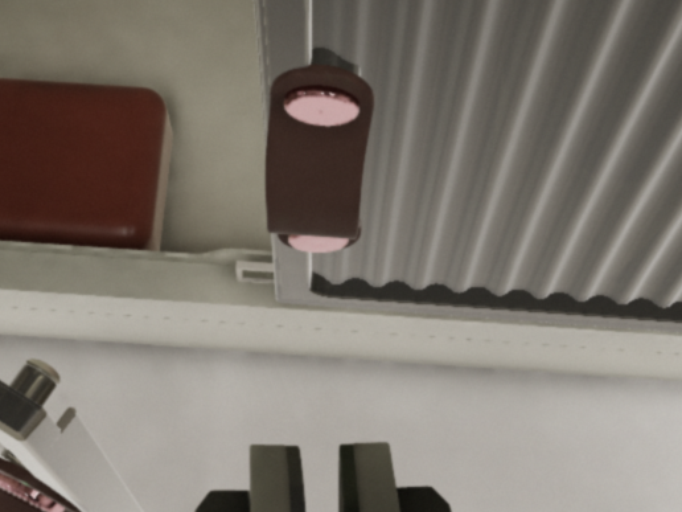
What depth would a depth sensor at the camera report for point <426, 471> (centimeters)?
44.9 cm.
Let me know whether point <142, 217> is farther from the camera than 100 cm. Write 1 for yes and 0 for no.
0
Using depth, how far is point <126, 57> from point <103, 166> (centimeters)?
6.6 cm.
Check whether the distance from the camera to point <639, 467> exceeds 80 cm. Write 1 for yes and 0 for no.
0
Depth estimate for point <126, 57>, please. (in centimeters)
48.7 cm.
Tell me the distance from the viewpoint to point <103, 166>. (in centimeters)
43.4 cm.
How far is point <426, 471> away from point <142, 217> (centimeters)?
11.7 cm.
